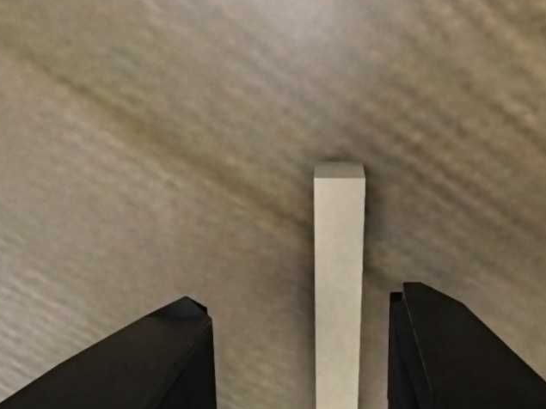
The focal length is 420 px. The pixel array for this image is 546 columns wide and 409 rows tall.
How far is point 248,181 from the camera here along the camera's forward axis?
9.1 centimetres

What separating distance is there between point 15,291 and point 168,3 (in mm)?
77

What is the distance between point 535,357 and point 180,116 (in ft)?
0.334

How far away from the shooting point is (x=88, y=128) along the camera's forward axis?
91 mm

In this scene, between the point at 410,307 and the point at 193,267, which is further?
the point at 193,267

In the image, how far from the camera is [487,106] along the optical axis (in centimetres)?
7.8

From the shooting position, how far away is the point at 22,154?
0.096 meters

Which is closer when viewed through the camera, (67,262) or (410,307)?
(410,307)

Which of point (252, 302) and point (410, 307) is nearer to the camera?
point (410, 307)

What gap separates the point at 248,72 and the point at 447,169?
45 mm

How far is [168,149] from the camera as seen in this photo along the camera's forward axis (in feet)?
0.298

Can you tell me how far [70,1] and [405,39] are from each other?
2.48 inches

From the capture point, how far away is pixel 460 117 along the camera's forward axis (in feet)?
0.261

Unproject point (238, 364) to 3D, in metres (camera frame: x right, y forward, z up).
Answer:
(-0.008, 0.112, -0.040)

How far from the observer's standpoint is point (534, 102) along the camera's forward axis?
0.076 metres

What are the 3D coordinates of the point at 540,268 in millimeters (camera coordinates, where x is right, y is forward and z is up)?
(61, 90, -15)

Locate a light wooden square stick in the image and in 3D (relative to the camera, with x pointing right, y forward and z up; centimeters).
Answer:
(330, 234), at (1.2, 8.2, -0.6)

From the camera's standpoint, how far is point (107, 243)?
0.336ft
